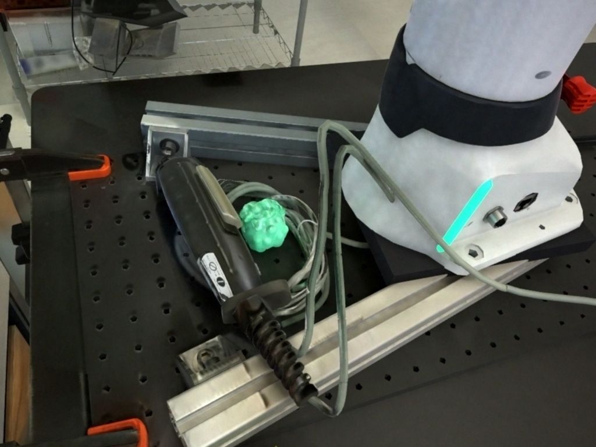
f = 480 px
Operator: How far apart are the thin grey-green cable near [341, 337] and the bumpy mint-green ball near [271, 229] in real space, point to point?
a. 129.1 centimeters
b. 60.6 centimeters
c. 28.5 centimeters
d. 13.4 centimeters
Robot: d
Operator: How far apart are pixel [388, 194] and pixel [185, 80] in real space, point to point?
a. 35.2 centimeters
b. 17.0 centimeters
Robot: a
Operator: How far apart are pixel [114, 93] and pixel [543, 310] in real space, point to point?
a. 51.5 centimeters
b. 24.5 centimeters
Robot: a
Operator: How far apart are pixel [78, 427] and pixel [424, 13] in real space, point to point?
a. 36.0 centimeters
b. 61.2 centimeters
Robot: a
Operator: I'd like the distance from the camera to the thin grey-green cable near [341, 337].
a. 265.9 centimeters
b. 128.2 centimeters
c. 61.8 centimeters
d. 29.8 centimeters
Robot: d
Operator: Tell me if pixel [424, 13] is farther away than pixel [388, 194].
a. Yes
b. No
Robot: b
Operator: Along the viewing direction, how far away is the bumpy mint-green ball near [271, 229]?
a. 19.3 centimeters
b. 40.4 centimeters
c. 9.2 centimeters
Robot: b
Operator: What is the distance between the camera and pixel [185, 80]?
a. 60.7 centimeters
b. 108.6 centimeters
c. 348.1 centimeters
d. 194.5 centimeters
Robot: a
